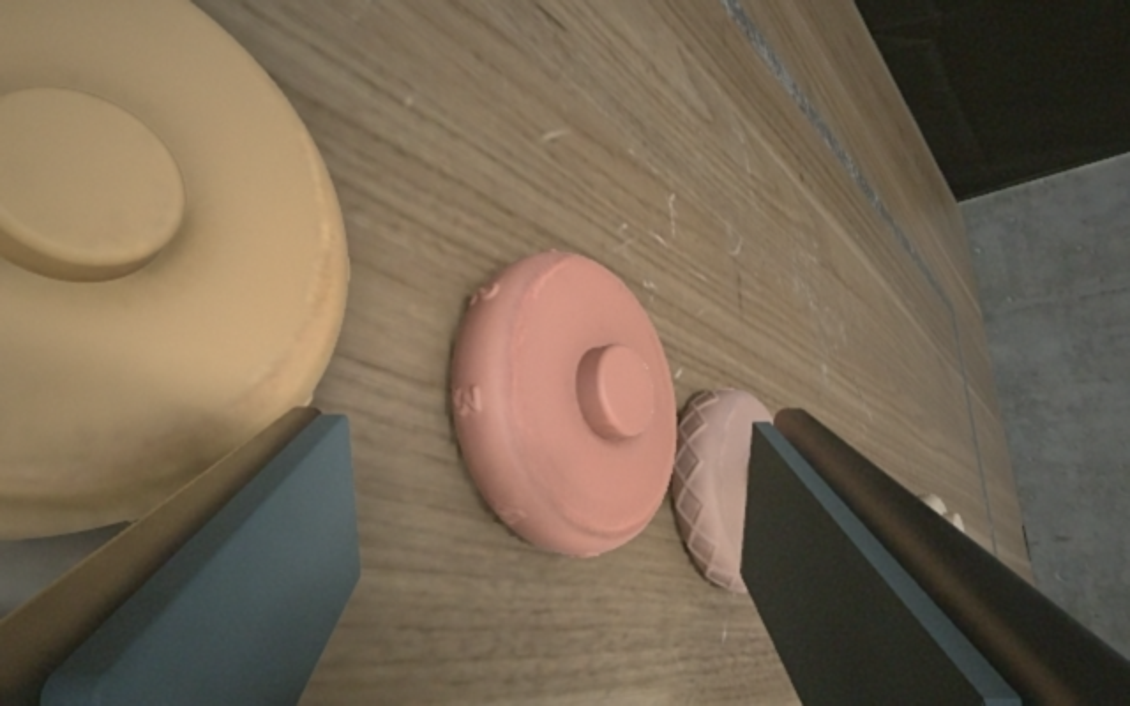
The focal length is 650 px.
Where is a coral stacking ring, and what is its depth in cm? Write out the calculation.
Pixel: (555, 334)
Edges: (516, 261), (611, 548)
Size in pixels = sqrt((611 - 516)**2 + (548 - 261)**2) = 302 px
Real size ~ 7.8 cm
Distance from the camera = focal length * real size / size in pixels = 650 * 7.8 / 302 = 16.8 cm
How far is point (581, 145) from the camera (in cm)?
22.5
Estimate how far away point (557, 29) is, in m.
0.228
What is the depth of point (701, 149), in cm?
30.2
